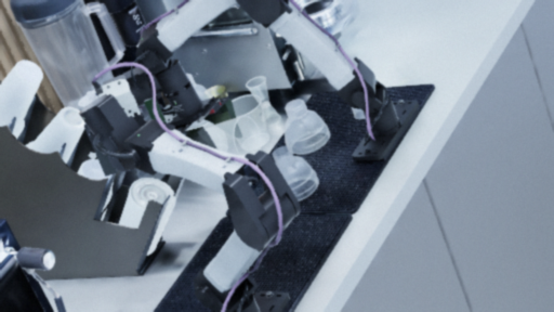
Compare the depth of the clear container @ 298,135 and the surface at 2,234; which is closer to the camera? -> the surface at 2,234
What's the additional depth of the surface at 438,38 compared with the surface at 167,306? Give it in cm. -> approx. 55 cm
Looking at this photo, is the surface at 368,178 or the surface at 242,250 farther from where the picture was taken? -> the surface at 368,178
Measure the straight-line distance from the surface at 156,5 to the clear container @ 298,135. Give it in cm. -> approx. 50 cm
What's the camera depth reading for the surface at 189,3? Give it in cm. -> approx. 298 cm
